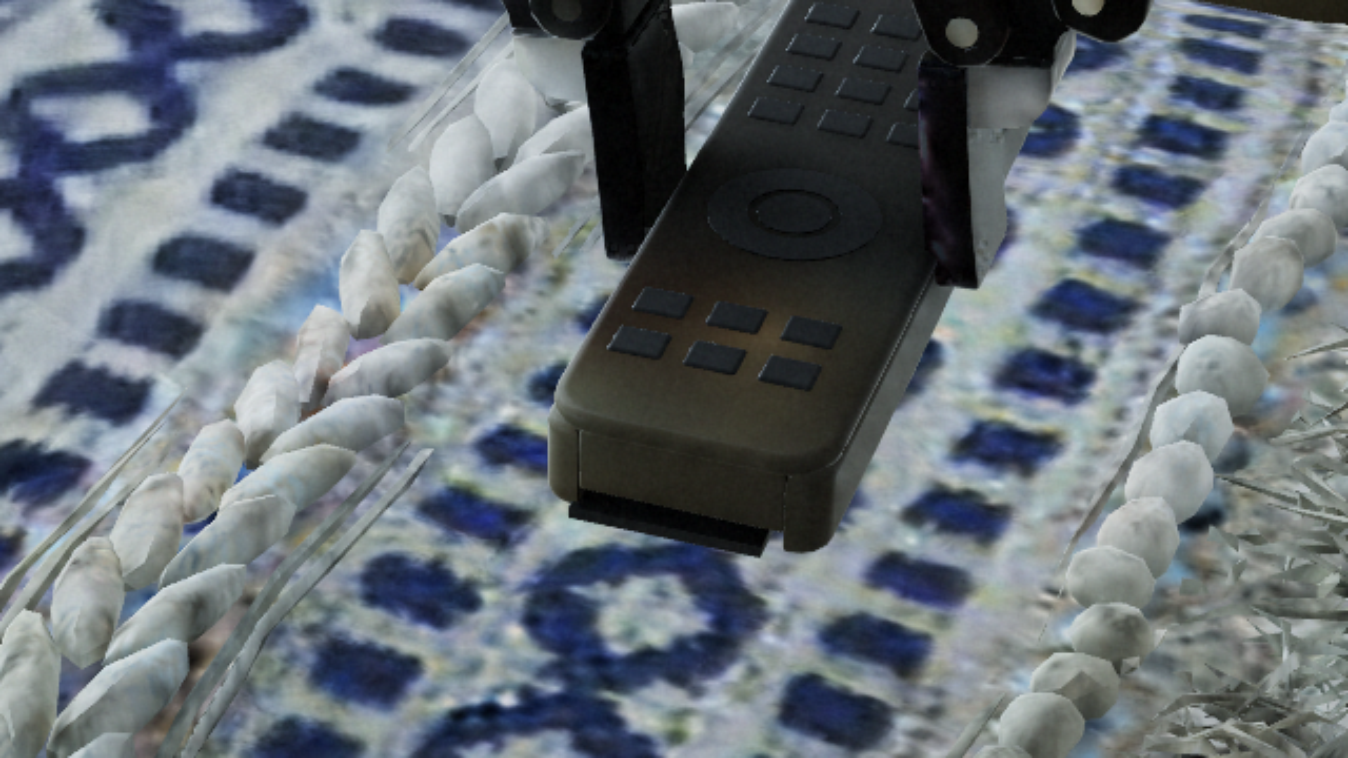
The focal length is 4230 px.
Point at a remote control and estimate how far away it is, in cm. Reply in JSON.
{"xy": [731, 428], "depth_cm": 57.9}
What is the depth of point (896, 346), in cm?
60.3
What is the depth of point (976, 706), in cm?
67.3
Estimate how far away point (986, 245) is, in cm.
62.5
